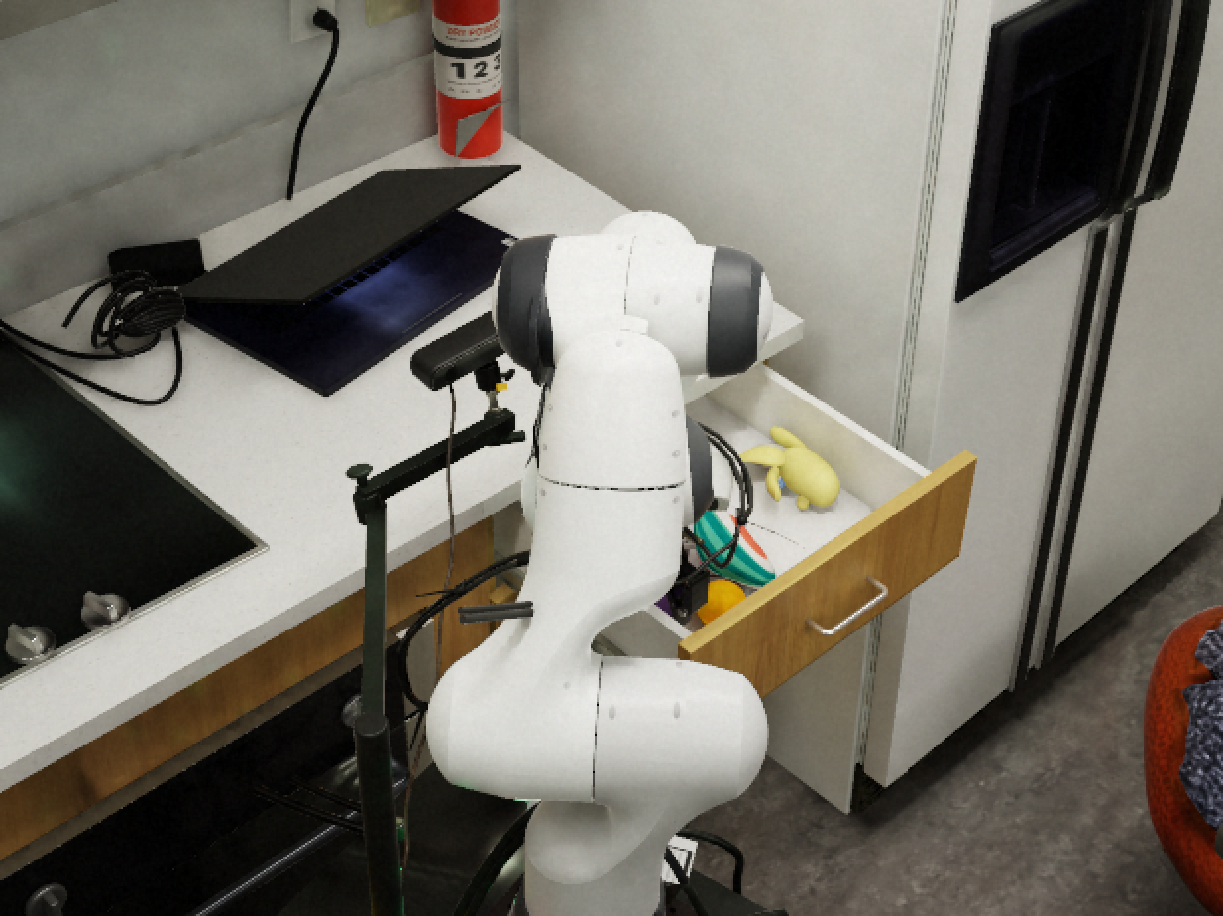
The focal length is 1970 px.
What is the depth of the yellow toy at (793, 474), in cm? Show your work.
Real span ≈ 10.8 cm
Edge pixels: (763, 444), (826, 507)
Span in the image = √((826 − 763)² + (507 − 444)²) = 89 px
Distance from the camera = focal length × real span / span in the image = 1970 × 10.8 / 89 = 239.1 cm
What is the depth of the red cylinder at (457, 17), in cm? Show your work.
Real span ≈ 8.4 cm
Edge pixels: (432, 18), (499, 17)
Span in the image = √((499 − 432)² + (18 − 17)²) = 67 px
Distance from the camera = focal length × real span / span in the image = 1970 × 8.4 / 67 = 247.0 cm
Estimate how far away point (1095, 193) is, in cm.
241.5
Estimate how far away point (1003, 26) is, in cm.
208.8
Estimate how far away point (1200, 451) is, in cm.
311.0
